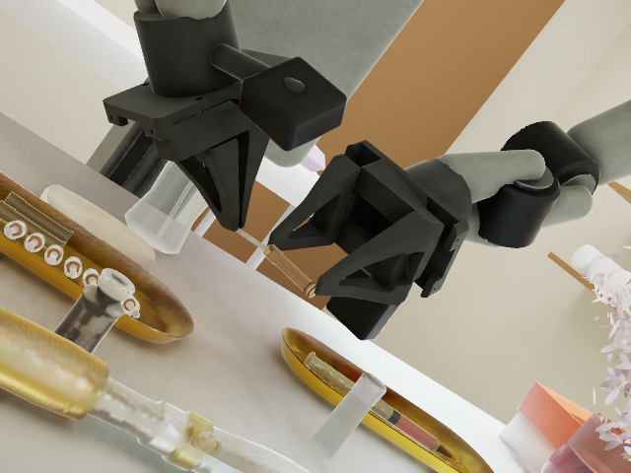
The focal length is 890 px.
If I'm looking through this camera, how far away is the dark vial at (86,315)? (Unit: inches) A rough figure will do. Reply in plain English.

Roughly 16 inches.

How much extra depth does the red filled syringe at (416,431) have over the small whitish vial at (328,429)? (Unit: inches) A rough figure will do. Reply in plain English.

It's 5 inches deeper.

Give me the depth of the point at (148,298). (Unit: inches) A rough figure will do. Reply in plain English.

Maybe 22 inches.

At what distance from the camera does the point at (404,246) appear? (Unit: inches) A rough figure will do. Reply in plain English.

It's about 22 inches away.

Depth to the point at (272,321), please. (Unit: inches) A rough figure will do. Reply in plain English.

Estimated at 28 inches.

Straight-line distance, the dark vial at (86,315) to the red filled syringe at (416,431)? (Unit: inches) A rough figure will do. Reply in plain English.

Best guess: 13 inches.

